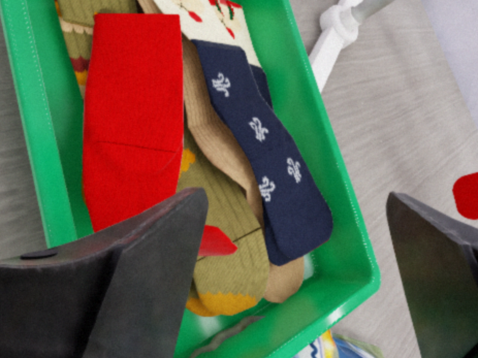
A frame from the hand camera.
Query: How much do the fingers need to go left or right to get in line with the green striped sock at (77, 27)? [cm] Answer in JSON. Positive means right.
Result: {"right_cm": -16.6}
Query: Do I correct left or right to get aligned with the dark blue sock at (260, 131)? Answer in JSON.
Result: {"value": "left"}
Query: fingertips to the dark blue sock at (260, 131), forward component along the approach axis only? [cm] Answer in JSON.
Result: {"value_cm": 13.5}
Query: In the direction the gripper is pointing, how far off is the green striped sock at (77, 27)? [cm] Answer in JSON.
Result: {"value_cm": 15.5}
